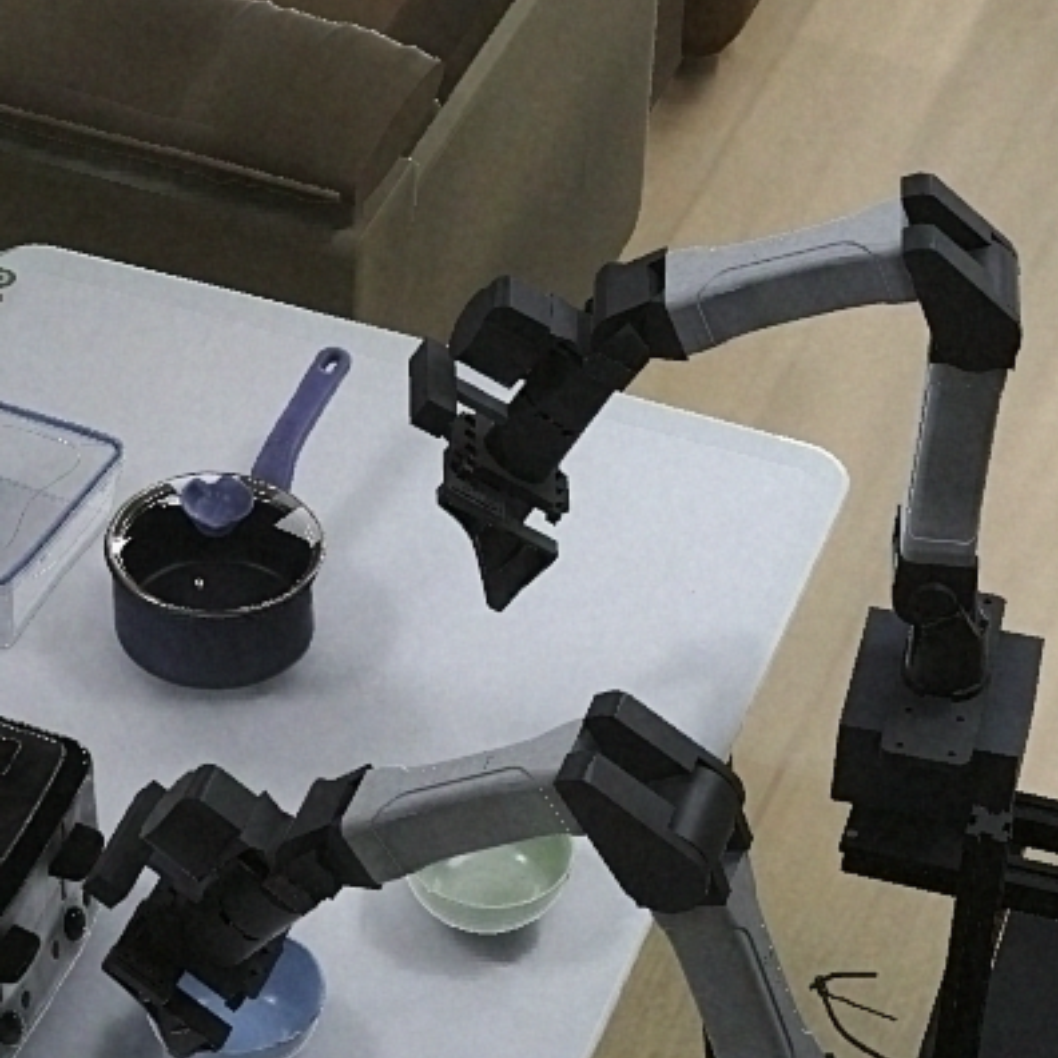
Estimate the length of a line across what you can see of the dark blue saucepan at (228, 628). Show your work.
Real span ~ 15.5 cm
Endpoints: (112, 604), (309, 645)
Span in pixels = sqrt((309 - 112)**2 + (645 - 604)**2) = 201 px
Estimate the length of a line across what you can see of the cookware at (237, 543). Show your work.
Real span ~ 16.8 cm
Endpoints: (106, 543), (325, 543)
Span in pixels = 325 - 106 = 219 px
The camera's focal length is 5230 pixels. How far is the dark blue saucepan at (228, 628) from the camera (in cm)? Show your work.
Depth = focal length * real span / span in pixels = 5230 * 15.5 / 201 = 403.3 cm
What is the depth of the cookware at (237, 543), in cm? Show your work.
Depth = focal length * real span / span in pixels = 5230 * 16.8 / 219 = 401.2 cm
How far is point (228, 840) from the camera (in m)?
3.49
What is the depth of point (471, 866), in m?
3.94
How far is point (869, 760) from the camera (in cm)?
403.0
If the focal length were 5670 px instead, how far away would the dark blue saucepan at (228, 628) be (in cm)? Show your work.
Depth = focal length * real span / span in pixels = 5670 * 15.5 / 201 = 437.2 cm
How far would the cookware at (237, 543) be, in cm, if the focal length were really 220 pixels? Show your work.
Depth = focal length * real span / span in pixels = 220 * 16.8 / 219 = 16.9 cm
